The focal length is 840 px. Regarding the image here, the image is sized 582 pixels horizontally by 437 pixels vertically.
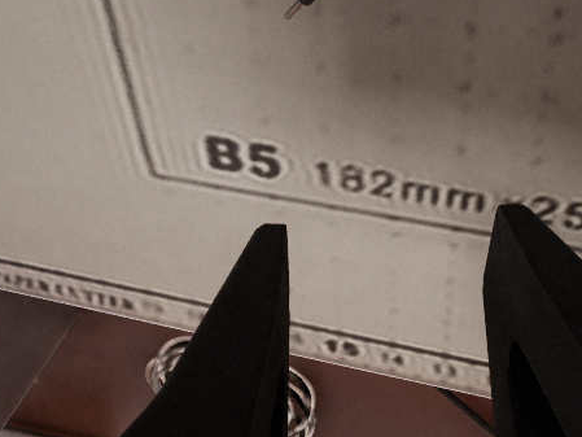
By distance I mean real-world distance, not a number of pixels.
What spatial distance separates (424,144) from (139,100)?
0.045 metres

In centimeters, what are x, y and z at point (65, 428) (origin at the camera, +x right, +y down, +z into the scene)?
(-8.9, 8.3, 33.8)

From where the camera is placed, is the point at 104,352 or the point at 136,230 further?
the point at 104,352

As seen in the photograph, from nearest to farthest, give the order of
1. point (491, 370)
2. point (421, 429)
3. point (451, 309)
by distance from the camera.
point (491, 370), point (451, 309), point (421, 429)

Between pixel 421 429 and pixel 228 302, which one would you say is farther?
pixel 421 429

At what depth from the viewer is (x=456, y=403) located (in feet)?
0.777

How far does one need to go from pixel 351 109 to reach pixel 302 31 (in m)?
0.014

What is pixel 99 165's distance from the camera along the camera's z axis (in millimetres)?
147

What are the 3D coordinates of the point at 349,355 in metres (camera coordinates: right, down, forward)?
(0.011, 0.027, 0.164)

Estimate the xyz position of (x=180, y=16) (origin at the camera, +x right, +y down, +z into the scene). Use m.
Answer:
(-0.015, -0.028, 0.118)

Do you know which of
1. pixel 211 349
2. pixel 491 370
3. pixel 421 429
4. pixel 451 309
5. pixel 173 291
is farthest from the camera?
pixel 421 429

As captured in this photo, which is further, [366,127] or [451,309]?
[451,309]

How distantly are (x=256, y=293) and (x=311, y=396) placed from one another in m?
0.188

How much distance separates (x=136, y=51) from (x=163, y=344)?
0.508 ft

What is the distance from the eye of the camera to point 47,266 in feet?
0.581

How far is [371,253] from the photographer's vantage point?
0.461 feet

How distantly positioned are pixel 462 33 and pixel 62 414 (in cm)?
26.9

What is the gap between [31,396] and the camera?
12.87 inches

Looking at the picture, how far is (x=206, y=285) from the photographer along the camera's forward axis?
0.534 ft

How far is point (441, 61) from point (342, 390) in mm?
164

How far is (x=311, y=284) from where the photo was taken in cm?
15.2

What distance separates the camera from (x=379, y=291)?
0.147 m

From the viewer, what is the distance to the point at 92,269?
0.172 metres
